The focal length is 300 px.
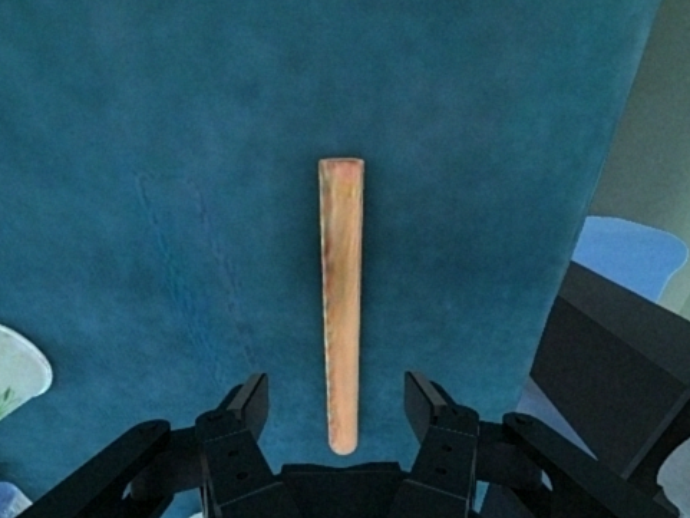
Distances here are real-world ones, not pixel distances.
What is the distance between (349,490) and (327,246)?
0.139 metres

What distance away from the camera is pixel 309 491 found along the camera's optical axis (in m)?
0.065

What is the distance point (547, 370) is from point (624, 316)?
120 millimetres

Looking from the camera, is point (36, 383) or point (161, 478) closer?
point (161, 478)

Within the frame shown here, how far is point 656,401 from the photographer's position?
0.295 metres

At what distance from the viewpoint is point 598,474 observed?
0.230 ft

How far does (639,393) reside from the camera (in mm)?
312

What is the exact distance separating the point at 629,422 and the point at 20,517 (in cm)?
47.0

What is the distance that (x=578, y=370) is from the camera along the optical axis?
1.272 ft

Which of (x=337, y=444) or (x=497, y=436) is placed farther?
(x=337, y=444)

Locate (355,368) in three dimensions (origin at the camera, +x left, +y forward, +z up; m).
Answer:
(-0.007, 0.226, -0.085)

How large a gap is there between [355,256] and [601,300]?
0.436 m

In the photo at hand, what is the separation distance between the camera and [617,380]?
336 millimetres

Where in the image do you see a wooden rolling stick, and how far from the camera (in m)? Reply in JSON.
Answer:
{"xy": [342, 287], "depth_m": 0.197}

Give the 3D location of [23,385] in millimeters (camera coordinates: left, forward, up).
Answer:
(250, 223, -99)

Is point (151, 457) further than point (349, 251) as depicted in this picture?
No

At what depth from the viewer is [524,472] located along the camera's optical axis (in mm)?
88

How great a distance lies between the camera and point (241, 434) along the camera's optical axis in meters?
0.078
